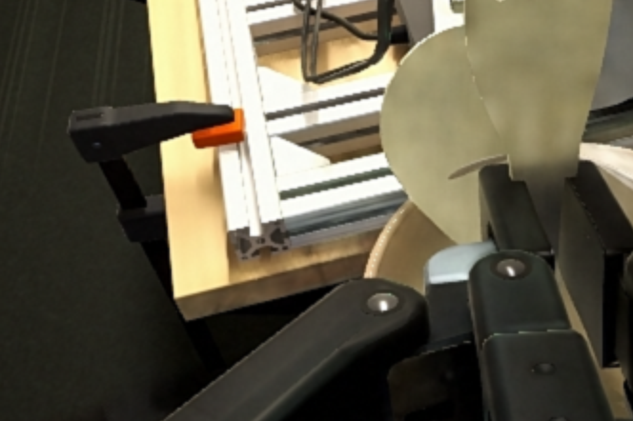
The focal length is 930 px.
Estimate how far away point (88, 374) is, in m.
1.464
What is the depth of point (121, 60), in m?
1.947
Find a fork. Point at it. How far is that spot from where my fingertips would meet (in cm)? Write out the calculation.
Where the fingertips would meet: at (534, 207), depth: about 17.5 cm
Fork: at (532, 63), depth: about 15.8 cm
Ahead = object depth - fingertip depth = 15.8 - 17.5 = -1.7 cm
Right of the fingertips: about -0.3 cm
Down from the fingertips: about -2.5 cm
Straight-line distance = sqrt(ahead^2 + right^2 + down^2) = sqrt((-1.7)^2 + (-0.3)^2 + (-2.5)^2) = 3.0 cm
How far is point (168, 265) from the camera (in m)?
0.774
